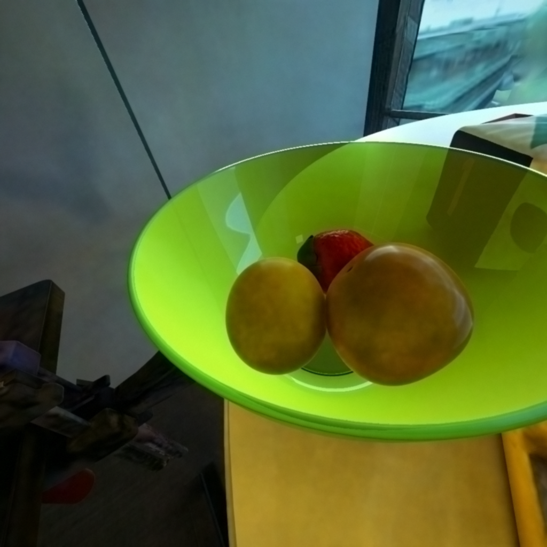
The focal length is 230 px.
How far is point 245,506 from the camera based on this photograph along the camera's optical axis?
0.093m

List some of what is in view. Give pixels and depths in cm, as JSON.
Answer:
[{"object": "orange-brown fruit", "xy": [396, 298], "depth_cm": 8.3}, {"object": "round fruit", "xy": [273, 319], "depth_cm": 9.4}]

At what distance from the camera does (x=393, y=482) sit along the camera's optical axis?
0.303ft

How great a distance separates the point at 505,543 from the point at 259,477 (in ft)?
0.286

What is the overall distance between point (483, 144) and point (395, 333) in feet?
0.459

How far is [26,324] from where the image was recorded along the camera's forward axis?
24.0cm

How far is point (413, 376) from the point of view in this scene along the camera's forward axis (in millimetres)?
87

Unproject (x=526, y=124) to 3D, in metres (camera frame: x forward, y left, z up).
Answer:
(0.132, -0.144, 0.085)

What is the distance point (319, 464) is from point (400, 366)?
5.7 centimetres

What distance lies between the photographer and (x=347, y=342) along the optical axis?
92mm

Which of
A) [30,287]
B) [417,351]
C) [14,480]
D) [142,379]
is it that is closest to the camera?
[417,351]

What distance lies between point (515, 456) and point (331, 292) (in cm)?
9.1

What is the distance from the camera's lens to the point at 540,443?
0.258 feet

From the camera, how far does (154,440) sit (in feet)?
0.989

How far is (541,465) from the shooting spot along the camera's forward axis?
0.262 ft

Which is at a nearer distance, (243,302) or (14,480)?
(243,302)

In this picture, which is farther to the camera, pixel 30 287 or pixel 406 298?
pixel 30 287

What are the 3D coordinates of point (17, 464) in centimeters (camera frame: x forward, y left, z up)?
(14.8, 16.4, -12.2)
